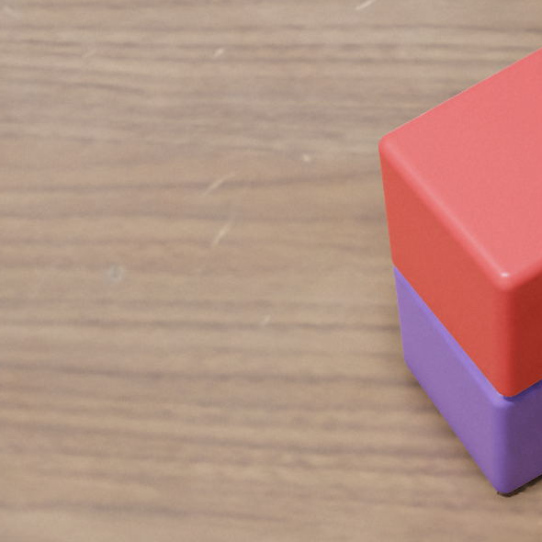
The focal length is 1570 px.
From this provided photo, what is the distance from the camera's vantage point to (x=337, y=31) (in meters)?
0.418

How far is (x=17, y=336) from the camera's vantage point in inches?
14.83

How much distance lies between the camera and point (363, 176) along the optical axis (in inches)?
15.36

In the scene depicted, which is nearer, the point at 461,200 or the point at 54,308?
the point at 461,200

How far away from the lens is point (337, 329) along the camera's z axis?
366 millimetres

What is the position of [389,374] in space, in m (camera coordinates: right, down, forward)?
(0.027, 0.023, 0.358)

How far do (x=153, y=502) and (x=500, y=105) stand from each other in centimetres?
12.1

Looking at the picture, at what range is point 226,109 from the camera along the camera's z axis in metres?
0.408

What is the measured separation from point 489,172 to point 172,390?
0.111 metres

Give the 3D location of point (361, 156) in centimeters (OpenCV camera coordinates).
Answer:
(2.3, -2.9, 39.4)

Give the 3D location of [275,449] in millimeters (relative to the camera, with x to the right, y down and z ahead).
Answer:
(1, 40, 351)

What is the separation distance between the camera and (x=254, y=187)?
393mm

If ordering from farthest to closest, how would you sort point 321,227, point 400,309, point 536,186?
point 321,227
point 400,309
point 536,186

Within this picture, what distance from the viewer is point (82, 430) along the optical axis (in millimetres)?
360

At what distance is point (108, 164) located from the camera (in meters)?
0.403

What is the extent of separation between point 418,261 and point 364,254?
2.89 inches

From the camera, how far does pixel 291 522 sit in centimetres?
34.1

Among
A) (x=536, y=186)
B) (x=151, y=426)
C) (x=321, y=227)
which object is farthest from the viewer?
(x=321, y=227)

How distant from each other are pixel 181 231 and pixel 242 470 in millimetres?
68

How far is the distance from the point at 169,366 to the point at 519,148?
0.116m

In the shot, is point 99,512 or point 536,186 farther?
point 99,512

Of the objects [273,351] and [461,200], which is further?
[273,351]

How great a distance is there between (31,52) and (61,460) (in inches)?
4.98
